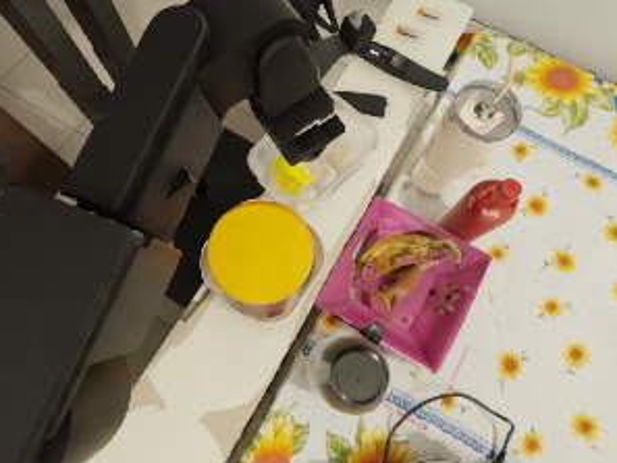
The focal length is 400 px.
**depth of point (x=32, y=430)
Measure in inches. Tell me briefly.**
Around 7.7 inches.

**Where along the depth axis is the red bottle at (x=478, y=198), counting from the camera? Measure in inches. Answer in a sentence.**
That's 25.6 inches.

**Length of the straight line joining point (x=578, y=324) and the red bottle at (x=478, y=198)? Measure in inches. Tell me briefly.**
Roughly 14.6 inches in a straight line.

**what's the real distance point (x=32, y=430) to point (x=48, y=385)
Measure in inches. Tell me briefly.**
Somewhere around 0.9 inches.

